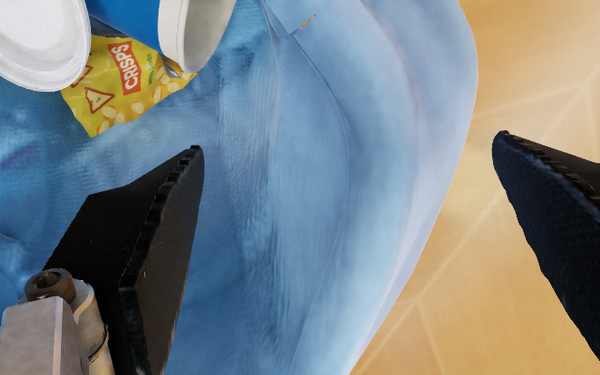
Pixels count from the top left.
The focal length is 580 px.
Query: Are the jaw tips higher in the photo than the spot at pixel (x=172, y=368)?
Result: Yes.
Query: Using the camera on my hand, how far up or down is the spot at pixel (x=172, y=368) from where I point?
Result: 93 mm down.
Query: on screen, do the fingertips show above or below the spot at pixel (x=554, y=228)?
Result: Above.
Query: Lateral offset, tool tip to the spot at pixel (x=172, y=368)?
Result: 54 mm left.
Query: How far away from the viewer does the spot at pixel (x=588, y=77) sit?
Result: 344 mm.
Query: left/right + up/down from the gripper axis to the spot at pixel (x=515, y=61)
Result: 119 mm right; 37 mm down.
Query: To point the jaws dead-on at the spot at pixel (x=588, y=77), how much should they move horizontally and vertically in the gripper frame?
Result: 163 mm right; 46 mm down.
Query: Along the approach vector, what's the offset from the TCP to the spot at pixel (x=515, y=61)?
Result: 213 mm.
